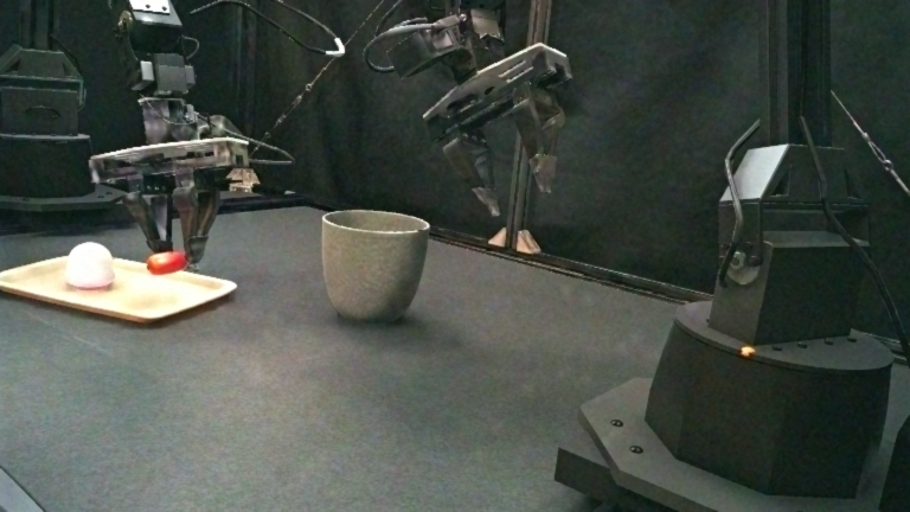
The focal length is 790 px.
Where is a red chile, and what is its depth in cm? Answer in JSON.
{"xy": [167, 267], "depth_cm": 73.0}
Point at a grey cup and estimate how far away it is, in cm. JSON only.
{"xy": [391, 249], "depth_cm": 73.3}
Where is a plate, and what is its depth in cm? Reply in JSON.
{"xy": [151, 298], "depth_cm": 77.8}
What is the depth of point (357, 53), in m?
1.260
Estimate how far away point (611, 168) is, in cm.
101.0
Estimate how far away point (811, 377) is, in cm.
41.7
